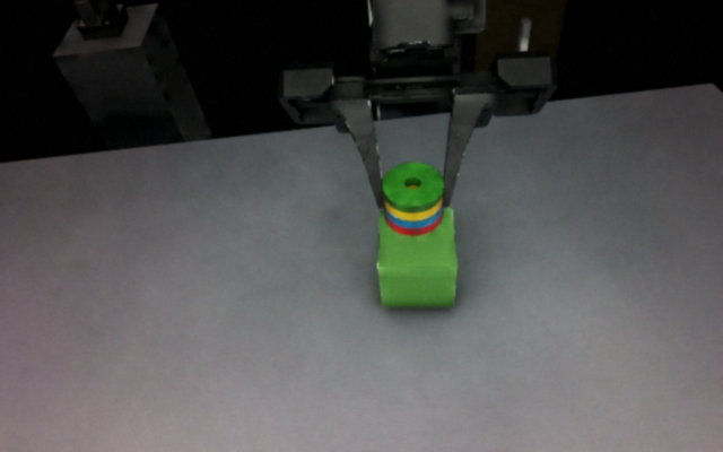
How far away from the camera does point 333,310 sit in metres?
0.441

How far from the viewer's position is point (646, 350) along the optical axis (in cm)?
39.1

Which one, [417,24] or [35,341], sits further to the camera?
[35,341]

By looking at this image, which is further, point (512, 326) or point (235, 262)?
point (235, 262)

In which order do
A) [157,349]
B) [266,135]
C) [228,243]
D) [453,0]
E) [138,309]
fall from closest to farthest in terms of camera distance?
[453,0] < [157,349] < [138,309] < [228,243] < [266,135]

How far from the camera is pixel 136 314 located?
0.457 m

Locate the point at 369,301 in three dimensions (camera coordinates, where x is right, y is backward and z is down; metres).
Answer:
(0.007, -0.443, 0.066)

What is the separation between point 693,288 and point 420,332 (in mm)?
230

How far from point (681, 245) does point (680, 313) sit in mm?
73

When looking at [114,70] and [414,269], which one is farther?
[114,70]

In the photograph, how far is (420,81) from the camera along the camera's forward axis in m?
0.348

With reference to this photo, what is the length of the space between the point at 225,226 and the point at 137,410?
0.626ft

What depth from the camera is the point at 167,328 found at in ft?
1.459

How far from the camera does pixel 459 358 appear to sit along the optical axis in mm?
401

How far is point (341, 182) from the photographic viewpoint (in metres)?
0.542

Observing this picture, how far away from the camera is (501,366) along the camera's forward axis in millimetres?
394

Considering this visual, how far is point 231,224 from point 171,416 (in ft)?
0.642

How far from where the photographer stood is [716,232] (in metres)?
0.456

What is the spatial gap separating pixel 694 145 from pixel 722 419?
297 millimetres

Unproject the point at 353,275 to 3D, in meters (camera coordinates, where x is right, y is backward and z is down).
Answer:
(-0.008, -0.463, 0.045)

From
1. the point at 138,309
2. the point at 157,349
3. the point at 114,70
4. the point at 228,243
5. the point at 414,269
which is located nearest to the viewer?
the point at 414,269

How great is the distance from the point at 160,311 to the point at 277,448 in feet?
0.561

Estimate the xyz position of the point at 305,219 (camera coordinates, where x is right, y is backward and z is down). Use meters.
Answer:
(-0.057, -0.512, -0.006)
